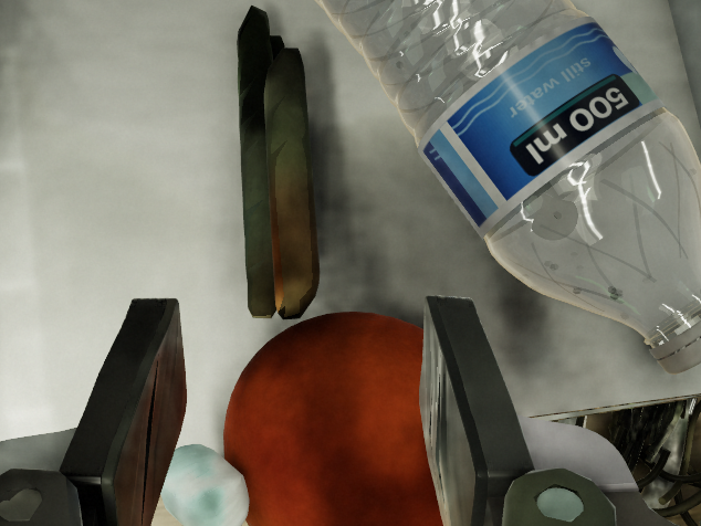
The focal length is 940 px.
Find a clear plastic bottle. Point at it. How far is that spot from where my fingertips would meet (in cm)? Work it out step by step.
Where the fingertips would meet: at (301, 341), depth ≈ 14.4 cm
Clear plastic bottle: at (519, 164), depth ≈ 25.5 cm
Forward = object depth - fingertip depth = 25.5 - 14.4 = 11.1 cm
Right of the fingertips ≈ 5.8 cm
Down from the fingertips ≈ -3.2 cm
Total distance = √(forward² + right² + down²) = √(11.1² + 5.8² + (-3.2)²) = 12.9 cm
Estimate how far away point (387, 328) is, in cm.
24.7
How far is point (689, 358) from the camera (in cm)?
25.8
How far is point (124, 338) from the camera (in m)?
0.127
